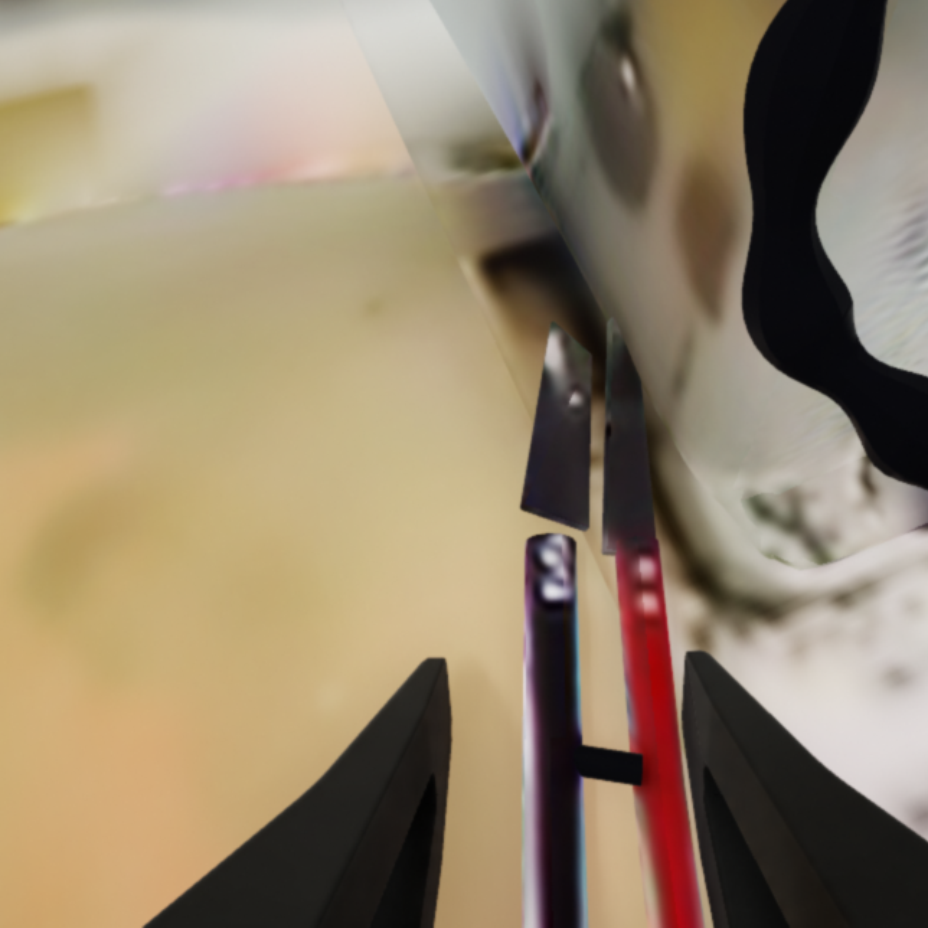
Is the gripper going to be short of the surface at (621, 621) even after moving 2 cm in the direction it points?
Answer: Nope.
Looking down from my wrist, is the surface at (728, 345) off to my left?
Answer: Nope.
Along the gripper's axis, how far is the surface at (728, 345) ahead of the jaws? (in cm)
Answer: To be level with the surface at (728, 345), the gripper must still advance 1.6 cm.
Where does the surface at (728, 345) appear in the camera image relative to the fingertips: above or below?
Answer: In the camera image, the surface at (728, 345) is above the fingertips.
